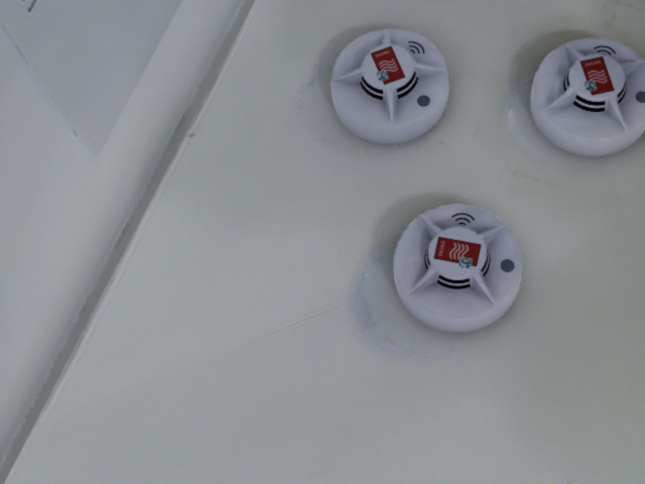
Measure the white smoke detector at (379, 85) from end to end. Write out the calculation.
Real span ~ 9.5 cm
Opposite edges: (330, 85), (448, 85)
Span in pixels = 448 - 330 = 118 px
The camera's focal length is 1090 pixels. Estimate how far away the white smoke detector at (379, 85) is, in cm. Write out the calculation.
Depth = focal length * real span / span in pixels = 1090 * 9.5 / 118 = 87.8 cm
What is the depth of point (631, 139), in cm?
85.6
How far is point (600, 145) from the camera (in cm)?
84.9
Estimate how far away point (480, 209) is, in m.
0.829
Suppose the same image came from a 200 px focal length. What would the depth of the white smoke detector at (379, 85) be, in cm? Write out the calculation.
Depth = focal length * real span / span in pixels = 200 * 9.5 / 118 = 16.1 cm
